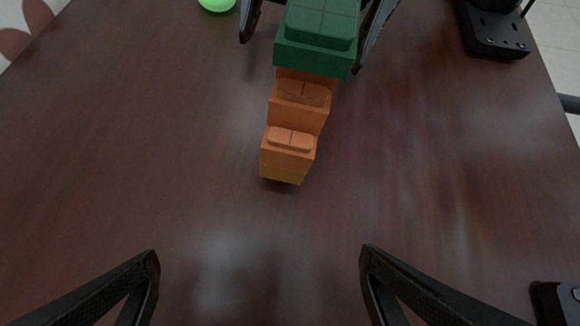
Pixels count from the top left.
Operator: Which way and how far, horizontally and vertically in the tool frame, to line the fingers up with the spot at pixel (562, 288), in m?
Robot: right 0.216 meters, down 0.057 meters
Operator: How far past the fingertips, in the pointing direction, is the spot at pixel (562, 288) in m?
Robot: ~0.022 meters
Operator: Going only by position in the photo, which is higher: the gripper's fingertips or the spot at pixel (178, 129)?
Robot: the spot at pixel (178, 129)
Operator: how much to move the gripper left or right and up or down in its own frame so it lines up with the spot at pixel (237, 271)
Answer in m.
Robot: left 0.017 meters, down 0.053 meters
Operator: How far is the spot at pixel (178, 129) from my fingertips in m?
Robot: ~0.156 meters
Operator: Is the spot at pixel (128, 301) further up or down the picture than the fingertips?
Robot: down
